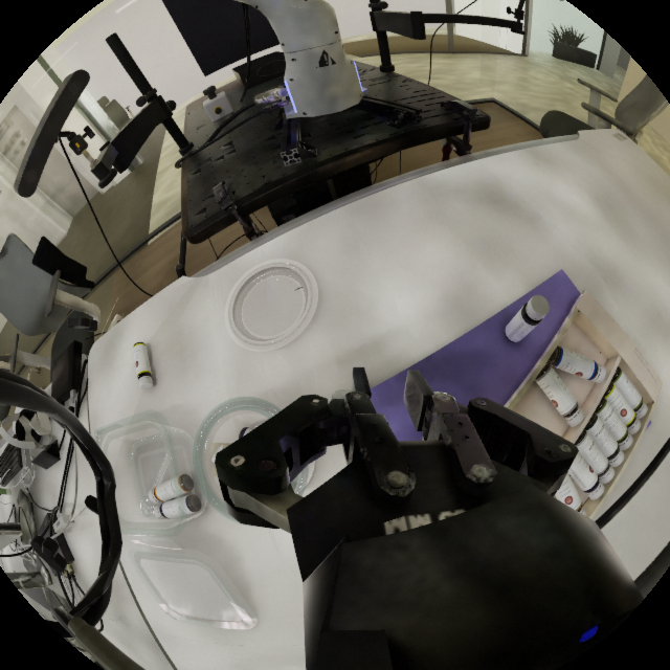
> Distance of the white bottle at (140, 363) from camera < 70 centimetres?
Yes
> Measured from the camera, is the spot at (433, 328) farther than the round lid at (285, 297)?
No
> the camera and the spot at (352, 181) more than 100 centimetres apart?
No
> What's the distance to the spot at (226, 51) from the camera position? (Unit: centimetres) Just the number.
82
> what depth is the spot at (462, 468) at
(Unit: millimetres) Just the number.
70
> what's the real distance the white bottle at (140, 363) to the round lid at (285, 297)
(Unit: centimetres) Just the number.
25
